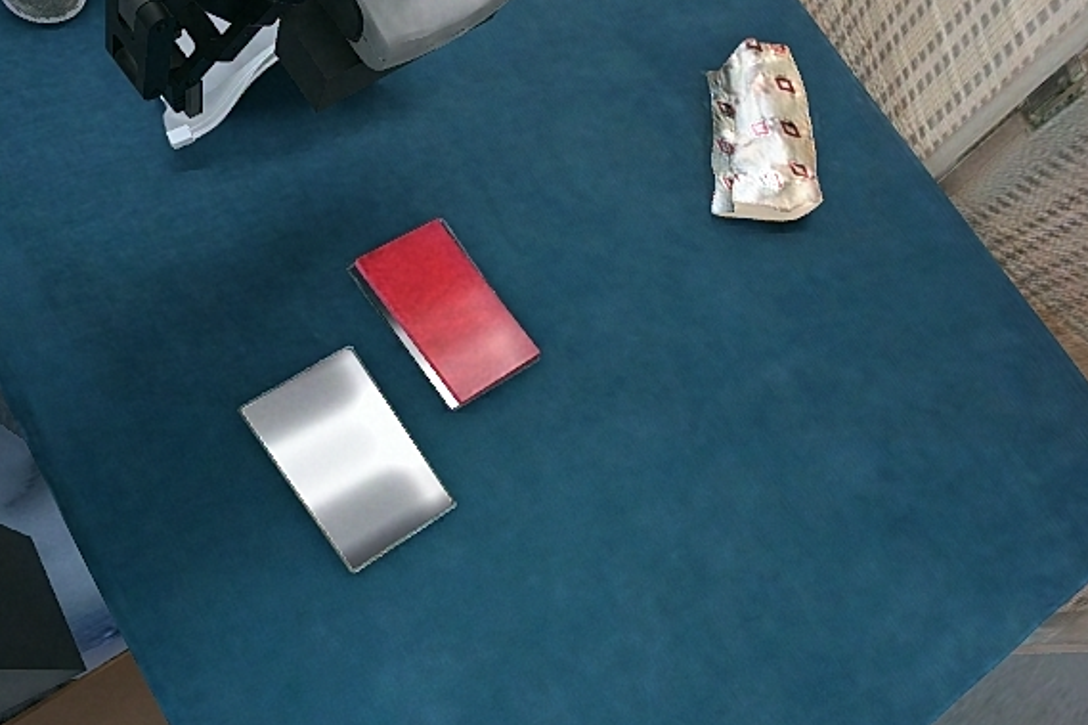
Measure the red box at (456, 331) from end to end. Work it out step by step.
Actual size ≈ 12.3 cm
Edge pixels: (392, 239), (495, 386)
Apparent size = √((495 − 392)² + (386 − 239)²) = 179 px
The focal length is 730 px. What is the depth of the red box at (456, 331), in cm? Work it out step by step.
Depth = focal length × actual size ÷ apparent size = 730 × 12.3 ÷ 179 = 50.2 cm
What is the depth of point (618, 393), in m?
0.509
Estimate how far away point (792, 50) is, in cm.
65.0
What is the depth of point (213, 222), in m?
0.476
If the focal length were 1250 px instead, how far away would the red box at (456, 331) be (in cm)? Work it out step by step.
Depth = focal length × actual size ÷ apparent size = 1250 × 12.3 ÷ 179 = 85.9 cm
